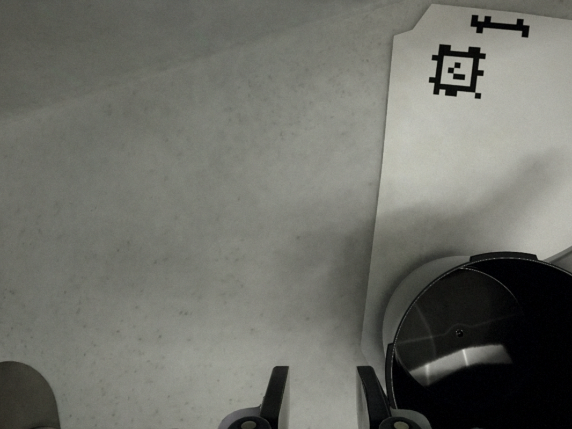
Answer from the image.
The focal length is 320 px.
[INFO] lateral move to align with the spot at column 205, row 12 (centimeters; positive means right): -8.0
[INFO] the spot at column 15, row 319 lateral position vs fingertips (centimeters; use signs: + is right): -24.8
[INFO] Vertical direction from the gripper's centerline to the spot at column 205, row 12 in wrist view: up
[INFO] the spot at column 69, row 22 vertical alignment error from the gripper axis, hand camera (centimeters; count up as positive): 19.6
[INFO] the spot at column 69, row 22 side relative to gripper (left/right): left
